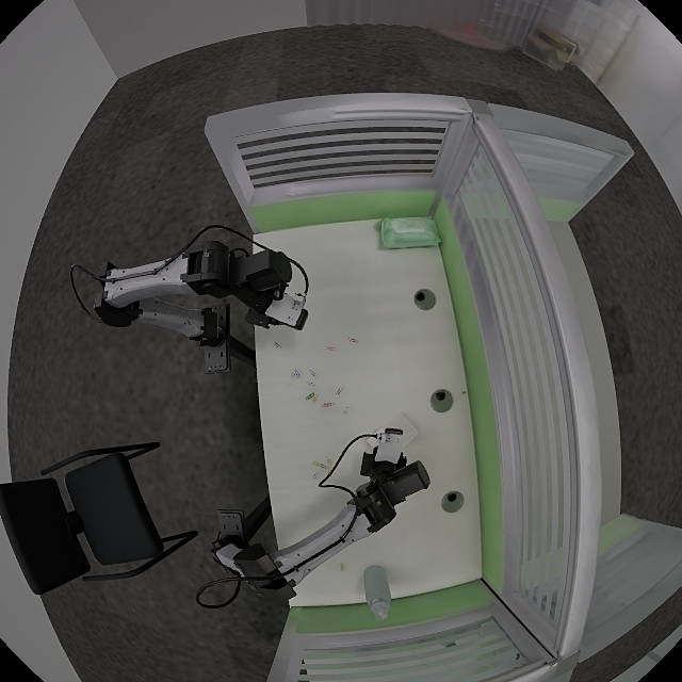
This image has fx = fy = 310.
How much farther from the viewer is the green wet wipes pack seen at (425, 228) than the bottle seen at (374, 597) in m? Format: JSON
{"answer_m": 0.318}
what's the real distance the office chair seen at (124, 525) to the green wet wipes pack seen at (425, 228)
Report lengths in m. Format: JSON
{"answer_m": 1.687}
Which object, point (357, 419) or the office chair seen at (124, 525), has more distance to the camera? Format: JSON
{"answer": "office chair seen at (124, 525)"}
